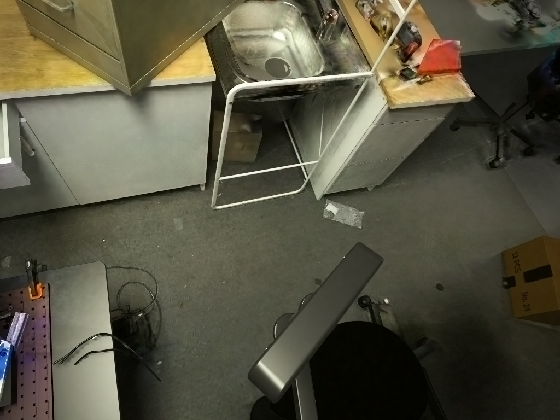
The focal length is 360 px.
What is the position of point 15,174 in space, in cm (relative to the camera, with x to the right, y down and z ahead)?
(-74.6, -10.1, 100.5)

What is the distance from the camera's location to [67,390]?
885 millimetres

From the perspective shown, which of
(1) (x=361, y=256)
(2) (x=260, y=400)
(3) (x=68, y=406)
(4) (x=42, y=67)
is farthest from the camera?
(2) (x=260, y=400)

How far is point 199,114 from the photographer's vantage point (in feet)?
4.55

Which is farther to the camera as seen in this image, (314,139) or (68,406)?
(314,139)

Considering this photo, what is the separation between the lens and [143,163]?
156.4cm

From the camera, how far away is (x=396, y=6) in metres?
1.12

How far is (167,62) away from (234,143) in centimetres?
82.2

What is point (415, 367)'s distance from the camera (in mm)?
1392

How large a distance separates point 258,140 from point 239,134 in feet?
0.38

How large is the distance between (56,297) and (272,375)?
91.4 centimetres

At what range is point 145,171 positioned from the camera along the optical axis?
64.04 inches

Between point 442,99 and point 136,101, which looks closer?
point 136,101

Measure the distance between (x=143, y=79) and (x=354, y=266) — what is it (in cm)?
99.9

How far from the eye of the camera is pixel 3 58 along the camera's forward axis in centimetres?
105.0

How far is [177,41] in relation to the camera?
1141mm

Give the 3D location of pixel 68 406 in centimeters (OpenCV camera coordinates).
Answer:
(-51.8, 48.1, 87.2)
